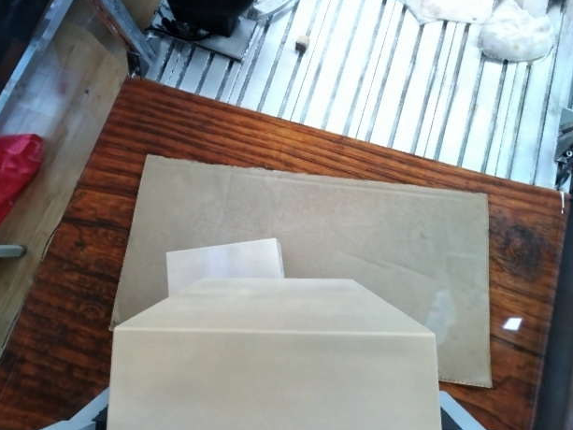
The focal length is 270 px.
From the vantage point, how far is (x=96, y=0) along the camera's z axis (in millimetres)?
339

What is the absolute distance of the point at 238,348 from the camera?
0.050 metres

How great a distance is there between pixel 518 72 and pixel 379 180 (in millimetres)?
328

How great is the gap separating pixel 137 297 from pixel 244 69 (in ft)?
1.429

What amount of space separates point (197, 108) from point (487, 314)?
0.582m

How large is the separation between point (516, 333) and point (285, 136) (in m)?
0.475

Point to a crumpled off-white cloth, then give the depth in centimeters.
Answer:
(527,22), 47.3 centimeters

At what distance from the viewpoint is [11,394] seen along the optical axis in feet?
1.349

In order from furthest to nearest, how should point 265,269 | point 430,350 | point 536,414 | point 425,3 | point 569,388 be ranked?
1. point 425,3
2. point 536,414
3. point 569,388
4. point 265,269
5. point 430,350

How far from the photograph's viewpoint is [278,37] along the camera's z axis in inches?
19.15

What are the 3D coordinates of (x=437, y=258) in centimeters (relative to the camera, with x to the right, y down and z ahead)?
(23.9, 6.7, 44.0)

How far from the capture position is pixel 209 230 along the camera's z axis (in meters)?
0.436

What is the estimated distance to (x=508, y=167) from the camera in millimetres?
478

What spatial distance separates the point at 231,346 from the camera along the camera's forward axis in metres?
0.050

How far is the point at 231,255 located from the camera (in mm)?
139

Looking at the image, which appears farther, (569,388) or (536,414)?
(536,414)

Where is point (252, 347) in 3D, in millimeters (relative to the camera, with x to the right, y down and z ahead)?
(-6, 24, 50)

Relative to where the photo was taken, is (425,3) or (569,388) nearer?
(569,388)
